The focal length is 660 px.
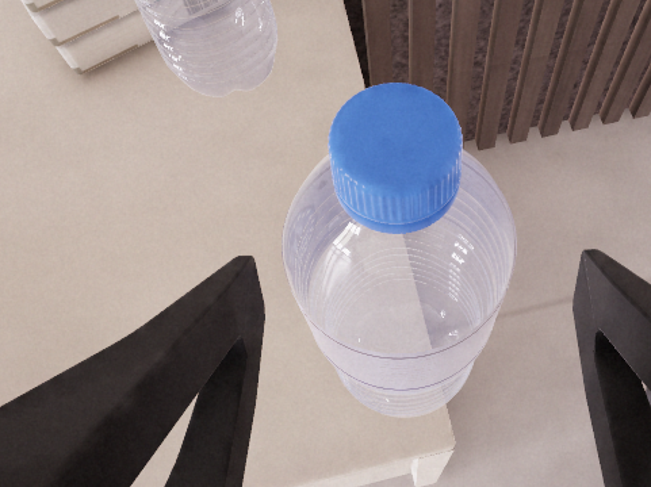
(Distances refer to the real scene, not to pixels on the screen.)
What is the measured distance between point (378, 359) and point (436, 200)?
59 millimetres

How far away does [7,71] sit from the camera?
1.354 feet

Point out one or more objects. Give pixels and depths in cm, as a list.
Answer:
- clear water bottle [439, 294]: 15.9 cm

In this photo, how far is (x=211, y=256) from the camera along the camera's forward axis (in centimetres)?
34.9

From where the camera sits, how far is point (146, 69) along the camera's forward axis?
40.2 cm

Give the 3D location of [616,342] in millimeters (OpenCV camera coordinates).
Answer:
(43, 15, 91)

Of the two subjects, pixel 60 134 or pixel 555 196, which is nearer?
pixel 60 134

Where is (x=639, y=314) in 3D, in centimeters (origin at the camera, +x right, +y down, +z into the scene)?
(4.2, 1.0, 8.2)

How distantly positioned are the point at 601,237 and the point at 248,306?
58.7 cm

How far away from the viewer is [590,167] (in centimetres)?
65.5

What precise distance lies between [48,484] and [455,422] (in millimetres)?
551

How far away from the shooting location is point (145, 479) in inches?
12.17

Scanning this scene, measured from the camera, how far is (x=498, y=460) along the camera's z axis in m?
0.555

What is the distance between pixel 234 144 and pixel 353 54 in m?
0.089

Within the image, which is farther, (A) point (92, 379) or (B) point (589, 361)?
(B) point (589, 361)

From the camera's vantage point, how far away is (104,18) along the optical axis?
1.245 ft

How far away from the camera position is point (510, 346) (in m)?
0.592

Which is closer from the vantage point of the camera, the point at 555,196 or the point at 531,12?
the point at 531,12
